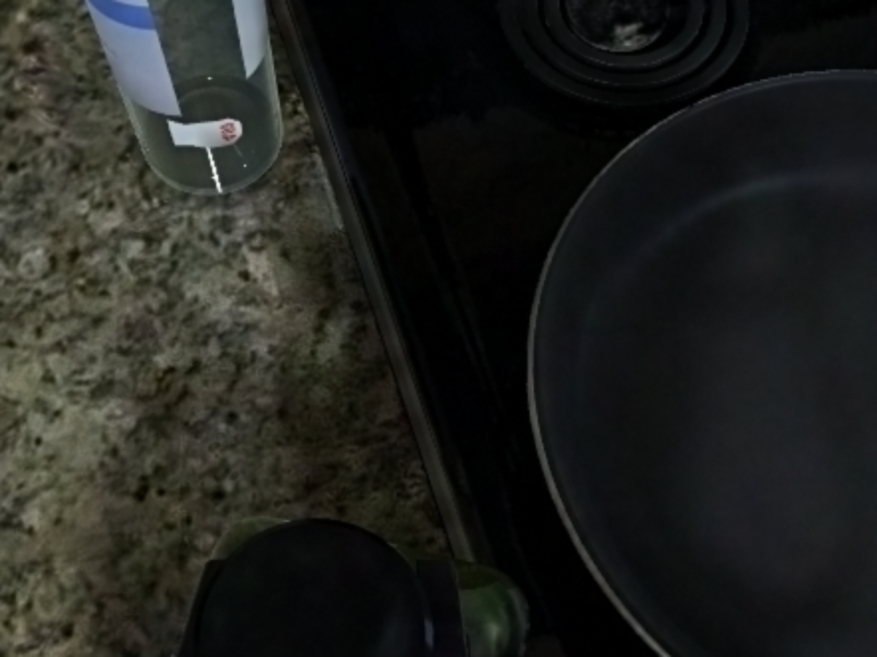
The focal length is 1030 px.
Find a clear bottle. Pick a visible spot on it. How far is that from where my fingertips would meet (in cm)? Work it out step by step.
Where the fingertips would meet: at (330, 612), depth ≈ 17.9 cm
Clear bottle: at (201, 102), depth ≈ 45.1 cm
Forward = object depth - fingertip depth = 45.1 - 17.9 = 27.2 cm
Right of the fingertips ≈ -6.8 cm
Down from the fingertips ≈ -16.4 cm
Straight-line distance = √(forward² + right² + down²) = √(27.2² + (-6.8)² + (-16.4)²) = 32.5 cm
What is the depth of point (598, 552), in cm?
35.0
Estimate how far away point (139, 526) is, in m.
0.461
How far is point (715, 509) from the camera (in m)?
0.392
